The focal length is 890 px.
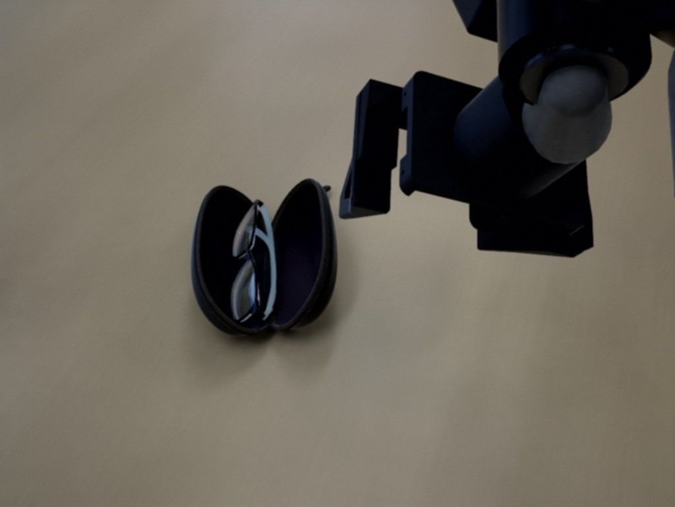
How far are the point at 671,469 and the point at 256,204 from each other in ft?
1.261

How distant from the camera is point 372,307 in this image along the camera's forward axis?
70.2 centimetres

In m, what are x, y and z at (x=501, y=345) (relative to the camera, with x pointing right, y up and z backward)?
(0.122, -0.068, -0.660)

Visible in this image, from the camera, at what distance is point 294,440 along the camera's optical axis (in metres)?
0.599

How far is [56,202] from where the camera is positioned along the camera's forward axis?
84.4cm

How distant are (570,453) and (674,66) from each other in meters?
0.336

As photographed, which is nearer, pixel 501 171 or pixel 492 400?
pixel 501 171

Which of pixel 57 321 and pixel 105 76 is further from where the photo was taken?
pixel 105 76

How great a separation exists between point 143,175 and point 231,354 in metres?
0.278

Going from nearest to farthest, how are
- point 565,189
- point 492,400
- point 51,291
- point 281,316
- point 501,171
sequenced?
point 501,171 < point 565,189 < point 492,400 < point 281,316 < point 51,291

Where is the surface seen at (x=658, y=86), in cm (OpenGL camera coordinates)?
(34.8, 18.1, -96.1)

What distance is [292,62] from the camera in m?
1.055

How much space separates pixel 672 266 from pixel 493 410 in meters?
0.221

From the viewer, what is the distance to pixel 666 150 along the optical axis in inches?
33.84

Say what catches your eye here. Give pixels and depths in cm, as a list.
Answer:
- folded glasses [239,292]: 69.3 cm

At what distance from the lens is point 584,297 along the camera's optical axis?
69.8 centimetres

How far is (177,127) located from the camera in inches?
37.27

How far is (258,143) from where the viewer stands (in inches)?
35.85
